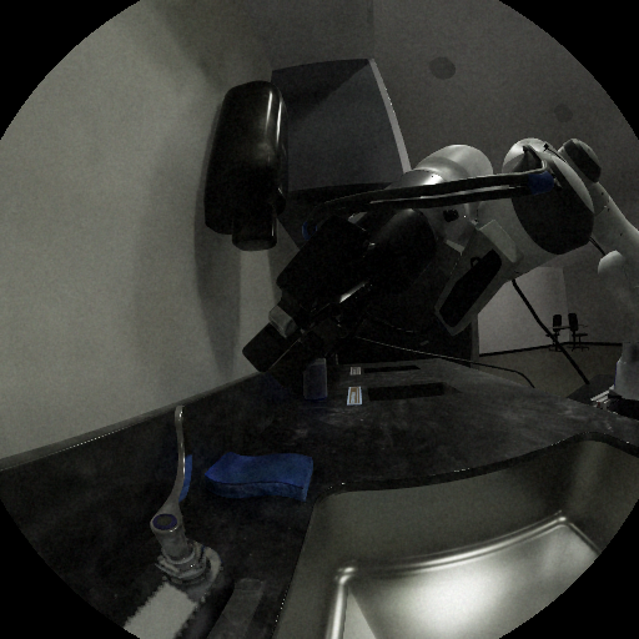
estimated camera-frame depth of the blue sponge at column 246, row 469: 8.9 inches
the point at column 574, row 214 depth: 4.5 inches
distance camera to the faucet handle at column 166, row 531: 3.1 inches
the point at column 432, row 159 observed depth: 8.4 inches
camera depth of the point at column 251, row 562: 4.6 inches
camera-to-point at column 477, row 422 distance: 13.2 inches
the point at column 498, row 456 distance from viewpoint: 8.7 inches
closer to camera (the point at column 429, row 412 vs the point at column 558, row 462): the point at column 558, row 462
